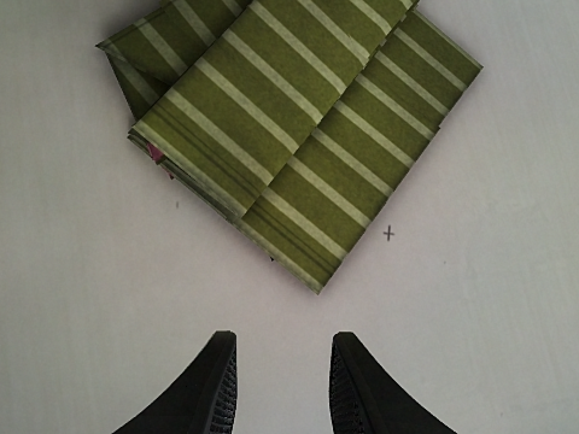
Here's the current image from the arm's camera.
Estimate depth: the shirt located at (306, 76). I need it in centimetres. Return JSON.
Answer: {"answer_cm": 25.8}
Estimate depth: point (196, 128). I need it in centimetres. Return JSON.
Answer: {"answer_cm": 23.4}
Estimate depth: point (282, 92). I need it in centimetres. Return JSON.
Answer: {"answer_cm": 25.3}
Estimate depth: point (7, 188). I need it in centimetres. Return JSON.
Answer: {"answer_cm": 23.9}
